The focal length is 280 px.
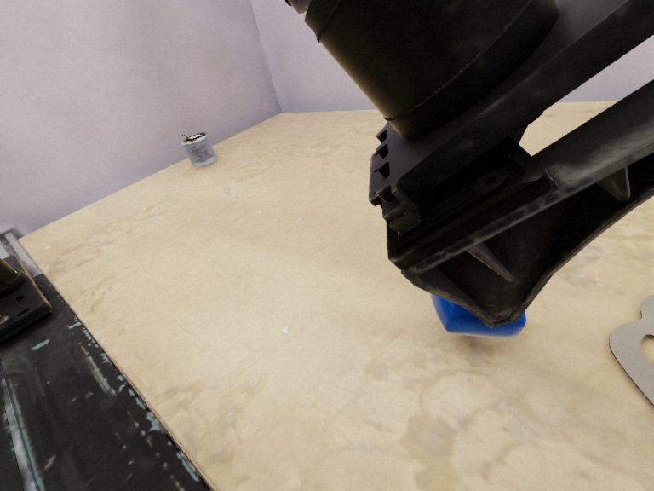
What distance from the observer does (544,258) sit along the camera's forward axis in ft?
0.36

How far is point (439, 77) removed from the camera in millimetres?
80

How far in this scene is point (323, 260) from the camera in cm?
28.5

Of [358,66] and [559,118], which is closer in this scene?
[358,66]

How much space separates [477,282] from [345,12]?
0.364ft

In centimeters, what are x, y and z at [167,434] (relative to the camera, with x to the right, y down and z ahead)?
(-10.3, 12.1, 17.8)

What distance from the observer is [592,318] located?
0.18m

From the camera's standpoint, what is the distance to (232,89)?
0.79m

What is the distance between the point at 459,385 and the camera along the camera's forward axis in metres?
0.17

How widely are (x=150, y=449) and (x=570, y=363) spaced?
0.26m

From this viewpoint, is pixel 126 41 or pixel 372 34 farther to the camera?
pixel 126 41

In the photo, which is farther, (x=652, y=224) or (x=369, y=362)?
(x=652, y=224)

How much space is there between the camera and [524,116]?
7.5 cm

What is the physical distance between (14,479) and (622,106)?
0.34m

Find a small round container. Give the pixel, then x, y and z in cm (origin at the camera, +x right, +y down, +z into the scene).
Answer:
(199, 154), at (-27.4, -19.5, 59.6)

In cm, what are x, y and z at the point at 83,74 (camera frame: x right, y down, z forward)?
(-48.2, -33.9, 54.9)

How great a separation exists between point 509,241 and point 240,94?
2.946 feet

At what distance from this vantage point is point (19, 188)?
20.34 inches
